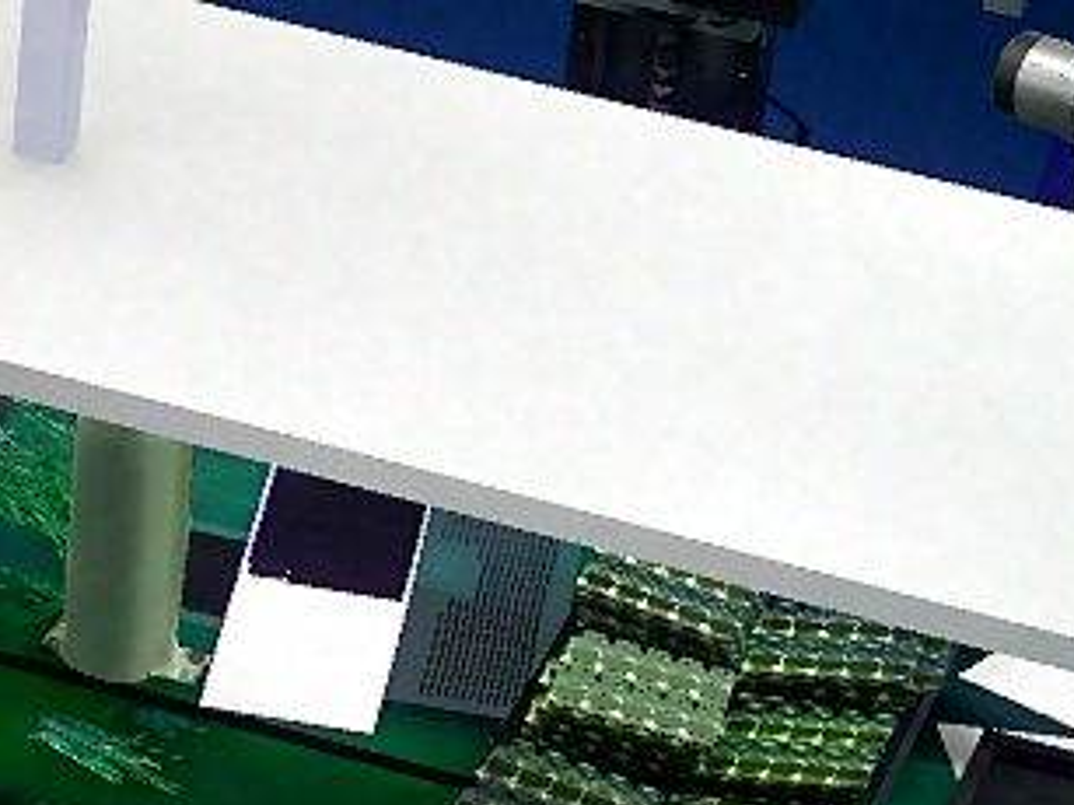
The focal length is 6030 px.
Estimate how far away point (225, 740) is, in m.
3.711
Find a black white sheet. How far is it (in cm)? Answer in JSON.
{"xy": [337, 666], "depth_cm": 377.2}
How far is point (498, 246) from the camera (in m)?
3.307
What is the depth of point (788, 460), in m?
3.137
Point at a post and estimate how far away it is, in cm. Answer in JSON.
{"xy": [120, 610], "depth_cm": 370.8}
